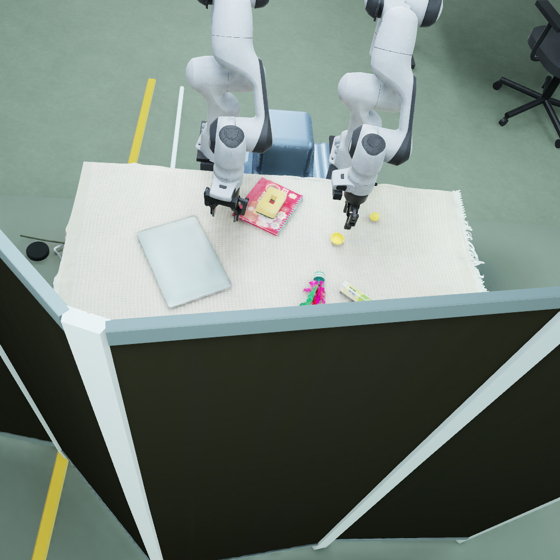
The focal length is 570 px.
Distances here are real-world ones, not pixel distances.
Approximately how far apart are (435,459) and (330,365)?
0.638 m

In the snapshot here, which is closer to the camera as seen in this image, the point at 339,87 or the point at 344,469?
the point at 344,469

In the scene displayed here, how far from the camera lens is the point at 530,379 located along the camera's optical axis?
88.2cm

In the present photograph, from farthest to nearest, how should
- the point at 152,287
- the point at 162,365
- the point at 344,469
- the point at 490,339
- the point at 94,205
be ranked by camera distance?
the point at 94,205 → the point at 152,287 → the point at 344,469 → the point at 490,339 → the point at 162,365

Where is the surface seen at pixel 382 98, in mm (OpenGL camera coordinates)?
(334, 590, -1865)

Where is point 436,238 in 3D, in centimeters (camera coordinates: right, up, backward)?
(55.8, 14.9, -204.1)

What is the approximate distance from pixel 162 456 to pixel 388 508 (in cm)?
93.9

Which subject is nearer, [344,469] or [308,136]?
[344,469]

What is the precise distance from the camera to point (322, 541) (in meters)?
1.955

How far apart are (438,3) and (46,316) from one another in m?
1.421

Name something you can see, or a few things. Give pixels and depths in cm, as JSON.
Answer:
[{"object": "grey laptop", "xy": [188, 247], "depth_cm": 185.5}, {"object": "colourful feather shuttlecock", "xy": [319, 277], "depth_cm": 183.4}, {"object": "yellow sponge", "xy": [264, 209], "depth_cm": 195.4}]

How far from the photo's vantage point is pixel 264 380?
72.4 cm

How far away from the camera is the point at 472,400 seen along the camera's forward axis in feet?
2.981

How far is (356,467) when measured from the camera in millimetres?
1181

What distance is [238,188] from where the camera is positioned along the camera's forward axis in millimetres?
1685

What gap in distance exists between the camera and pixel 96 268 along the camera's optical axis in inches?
70.16

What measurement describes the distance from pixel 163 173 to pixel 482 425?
1419 mm

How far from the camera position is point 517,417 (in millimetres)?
1022
